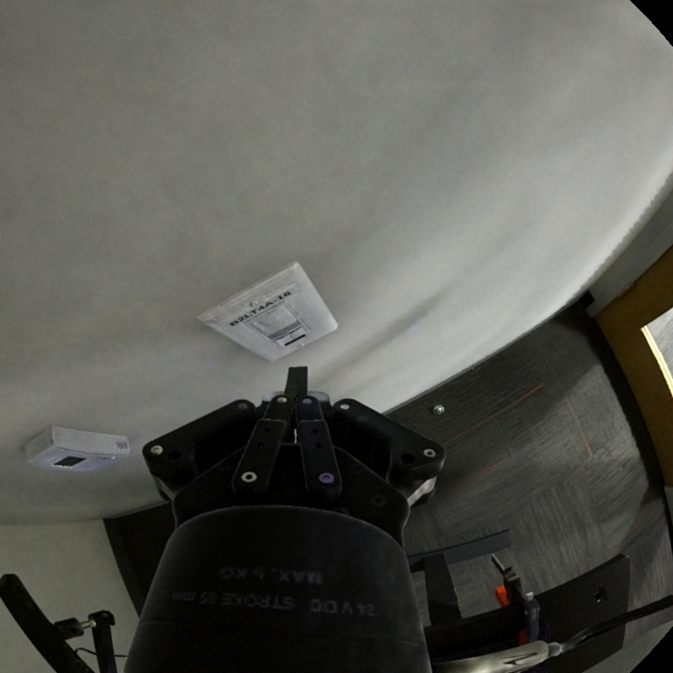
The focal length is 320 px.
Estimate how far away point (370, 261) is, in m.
0.227
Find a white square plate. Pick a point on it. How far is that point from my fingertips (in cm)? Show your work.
Where the fingertips would meet: at (298, 381), depth ≈ 20.0 cm
White square plate: at (273, 299), depth ≈ 21.0 cm
Ahead = object depth - fingertip depth = 21.0 - 20.0 = 1.0 cm
Right of the fingertips ≈ -1.7 cm
Down from the fingertips ≈ -5.3 cm
Total distance = √(ahead² + right² + down²) = √(1.0² + (-1.7)² + (-5.3)²) = 5.7 cm
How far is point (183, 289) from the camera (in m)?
0.173
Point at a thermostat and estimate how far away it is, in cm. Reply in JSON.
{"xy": [62, 452], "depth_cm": 24.7}
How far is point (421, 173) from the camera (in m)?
0.163
